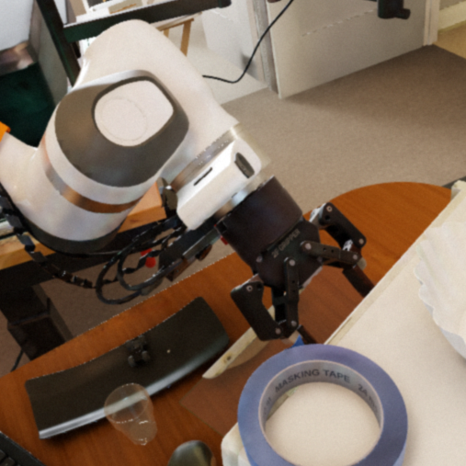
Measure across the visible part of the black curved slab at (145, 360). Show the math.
Real span ≈ 26.1 cm
Edges: (34, 415), (222, 323)
Span in the image = √((222 - 34)² + (415 - 323)²) = 209 px
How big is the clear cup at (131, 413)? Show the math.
Real span ≈ 7.2 cm
Edges: (118, 387), (146, 442)
Span in the image = √((146 - 118)² + (442 - 387)²) = 62 px
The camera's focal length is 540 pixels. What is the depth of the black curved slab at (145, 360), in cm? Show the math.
Depth = focal length · real span / span in the image = 540 · 26.1 / 209 = 67.4 cm
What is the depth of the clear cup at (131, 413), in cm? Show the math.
Depth = focal length · real span / span in the image = 540 · 7.2 / 62 = 62.7 cm
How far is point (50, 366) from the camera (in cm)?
74.2
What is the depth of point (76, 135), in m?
0.394
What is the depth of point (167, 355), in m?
0.699
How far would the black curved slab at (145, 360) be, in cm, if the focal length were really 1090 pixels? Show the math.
Depth = focal length · real span / span in the image = 1090 · 26.1 / 209 = 136.1 cm
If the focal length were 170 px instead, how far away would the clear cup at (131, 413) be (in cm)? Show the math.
Depth = focal length · real span / span in the image = 170 · 7.2 / 62 = 19.7 cm
